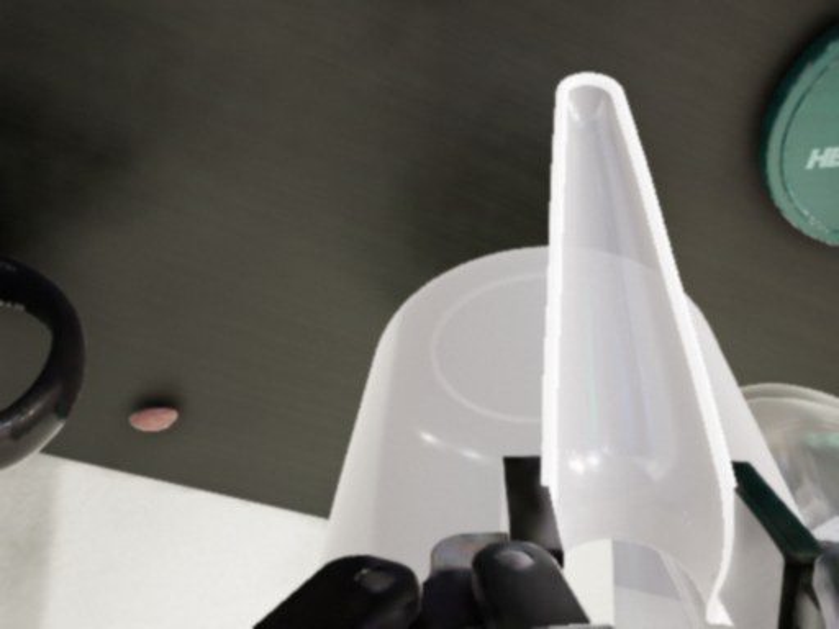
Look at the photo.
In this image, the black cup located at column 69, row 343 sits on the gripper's left.
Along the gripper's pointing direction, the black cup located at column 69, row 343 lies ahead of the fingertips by 8.1 cm.
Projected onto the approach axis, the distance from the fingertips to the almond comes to 16.6 cm.
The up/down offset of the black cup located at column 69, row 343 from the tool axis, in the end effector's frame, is 0.9 cm up.
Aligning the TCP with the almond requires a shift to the left.
